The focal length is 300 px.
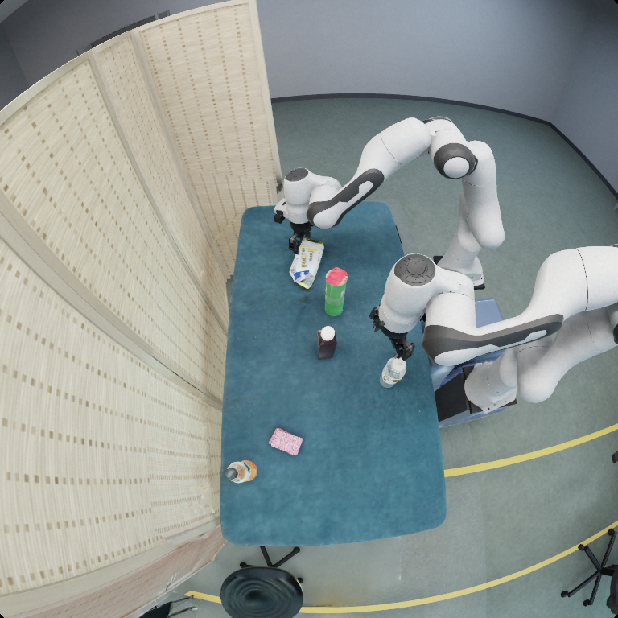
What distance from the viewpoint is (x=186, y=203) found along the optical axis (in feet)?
4.337

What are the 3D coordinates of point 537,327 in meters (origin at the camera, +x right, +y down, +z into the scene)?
(0.360, 0.030, 0.374)

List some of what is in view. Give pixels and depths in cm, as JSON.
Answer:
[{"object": "clear bottle", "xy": [387, 381], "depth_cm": 88.4}, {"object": "stool", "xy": [257, 596], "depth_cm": 81.7}, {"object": "dark purple grape juice bottle", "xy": [329, 350], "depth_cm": 95.1}, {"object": "orange drink bottle", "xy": [243, 468], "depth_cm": 70.7}, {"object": "green chip can", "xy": [331, 308], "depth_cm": 105.2}]

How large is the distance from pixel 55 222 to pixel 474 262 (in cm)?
129.0

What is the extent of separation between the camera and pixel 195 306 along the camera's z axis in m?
1.199

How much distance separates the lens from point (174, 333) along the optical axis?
2.965ft

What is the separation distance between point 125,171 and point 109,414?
0.622 metres

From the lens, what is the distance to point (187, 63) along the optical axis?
2.568 ft

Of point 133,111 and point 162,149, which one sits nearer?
point 133,111

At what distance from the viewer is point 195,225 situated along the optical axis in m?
1.446

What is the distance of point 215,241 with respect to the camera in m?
1.754

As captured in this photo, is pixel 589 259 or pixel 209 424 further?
pixel 209 424

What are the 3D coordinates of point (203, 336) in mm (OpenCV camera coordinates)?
(-454, 120, 1238)

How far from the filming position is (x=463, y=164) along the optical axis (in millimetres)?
597

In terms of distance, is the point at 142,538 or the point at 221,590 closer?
the point at 142,538

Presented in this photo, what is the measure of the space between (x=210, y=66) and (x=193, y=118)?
254mm

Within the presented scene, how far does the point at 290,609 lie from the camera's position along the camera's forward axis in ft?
2.554

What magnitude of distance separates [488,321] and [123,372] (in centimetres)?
120.0
